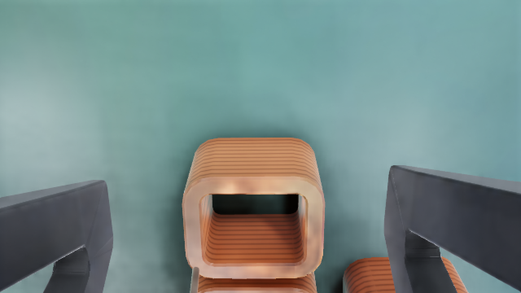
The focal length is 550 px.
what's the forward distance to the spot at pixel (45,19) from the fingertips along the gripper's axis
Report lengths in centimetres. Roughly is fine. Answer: about 3cm
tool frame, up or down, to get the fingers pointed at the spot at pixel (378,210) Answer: down
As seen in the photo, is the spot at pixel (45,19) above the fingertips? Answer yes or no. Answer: yes
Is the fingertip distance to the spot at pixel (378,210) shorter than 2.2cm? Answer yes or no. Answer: no
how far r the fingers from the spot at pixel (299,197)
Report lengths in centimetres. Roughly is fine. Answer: about 3cm
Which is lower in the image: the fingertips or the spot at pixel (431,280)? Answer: the spot at pixel (431,280)
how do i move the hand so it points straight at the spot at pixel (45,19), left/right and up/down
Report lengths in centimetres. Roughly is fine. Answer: 5cm left, then 3cm up
